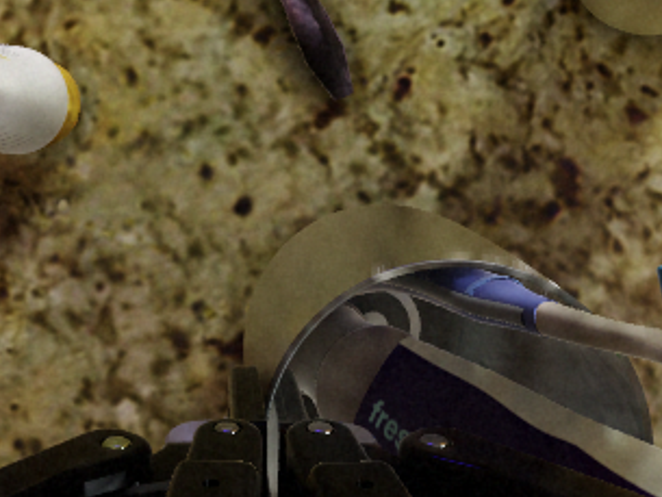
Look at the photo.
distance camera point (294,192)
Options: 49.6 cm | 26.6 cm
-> 26.6 cm
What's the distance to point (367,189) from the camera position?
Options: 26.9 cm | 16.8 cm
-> 26.9 cm
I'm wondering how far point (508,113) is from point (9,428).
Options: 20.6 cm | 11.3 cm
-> 20.6 cm
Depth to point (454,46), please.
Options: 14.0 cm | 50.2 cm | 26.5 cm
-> 26.5 cm
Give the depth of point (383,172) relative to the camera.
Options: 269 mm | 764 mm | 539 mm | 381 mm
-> 269 mm
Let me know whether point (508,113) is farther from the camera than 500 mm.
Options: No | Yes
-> No
